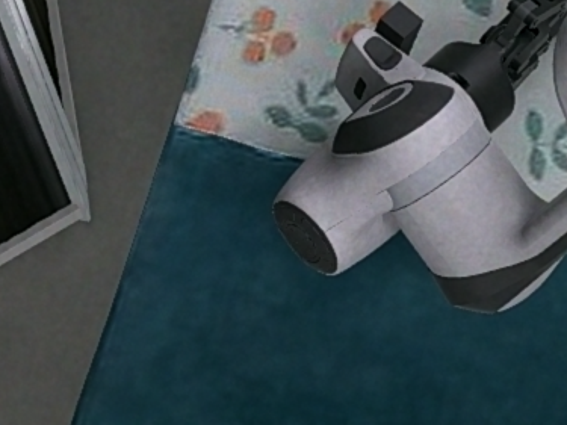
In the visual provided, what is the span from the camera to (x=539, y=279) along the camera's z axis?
425.0 centimetres

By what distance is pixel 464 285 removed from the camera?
425.0 cm

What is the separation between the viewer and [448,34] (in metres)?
4.524

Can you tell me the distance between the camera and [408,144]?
4222mm
